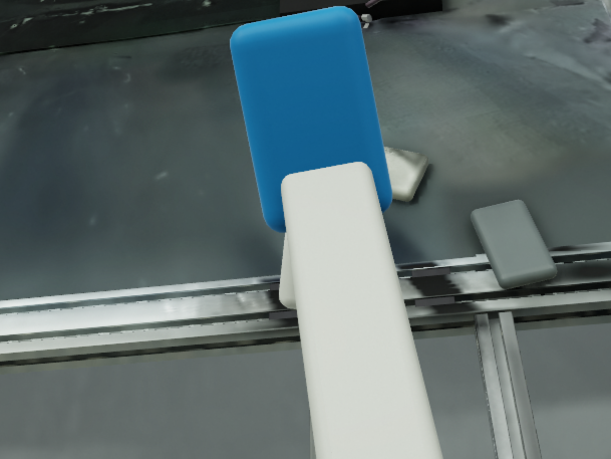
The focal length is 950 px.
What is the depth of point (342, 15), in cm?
33.6
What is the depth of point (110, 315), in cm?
80.7
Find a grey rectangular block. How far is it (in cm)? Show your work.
Location: (509, 252)
Opposite edges: (486, 255), (539, 233)
Apparent span = √((539 - 486)² + (255 - 233)²) = 57 px
Actual span ≈ 4.8 cm
Depth = focal length × actual span / apparent span = 950 × 4.8 / 57 = 80.0 cm
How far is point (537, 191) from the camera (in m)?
0.837
